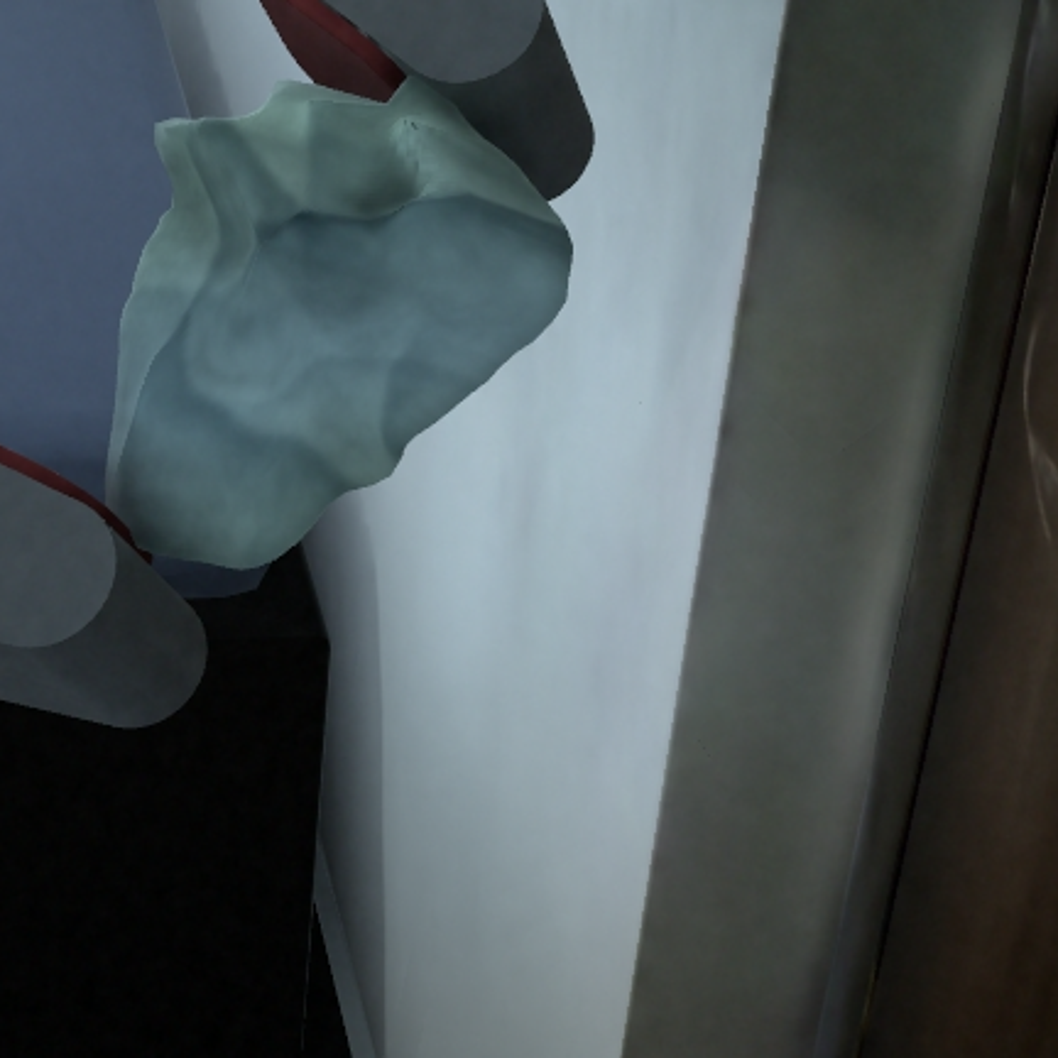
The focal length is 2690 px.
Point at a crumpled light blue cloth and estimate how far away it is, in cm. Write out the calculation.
Position in the image: (268, 307)
Endpoints: (107, 452), (465, 119)
Apparent size = √((465 - 107)² + (452 - 119)²) = 489 px
Actual size ≈ 6.2 cm
Distance from the camera = focal length · actual size / apparent size = 2690 · 6.2 / 489 = 34.1 cm
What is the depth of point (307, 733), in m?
1.549
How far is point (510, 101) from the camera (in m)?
0.334
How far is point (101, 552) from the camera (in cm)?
31.9
